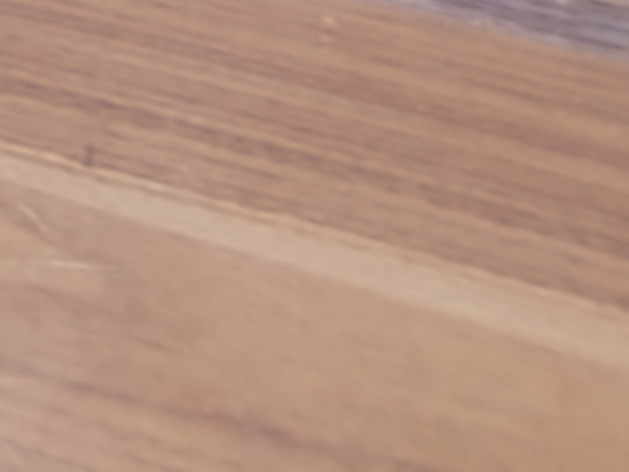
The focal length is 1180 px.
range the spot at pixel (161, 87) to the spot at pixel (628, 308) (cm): 11.6
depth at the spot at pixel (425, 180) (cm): 26.3
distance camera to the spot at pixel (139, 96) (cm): 27.4
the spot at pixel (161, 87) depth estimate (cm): 27.6
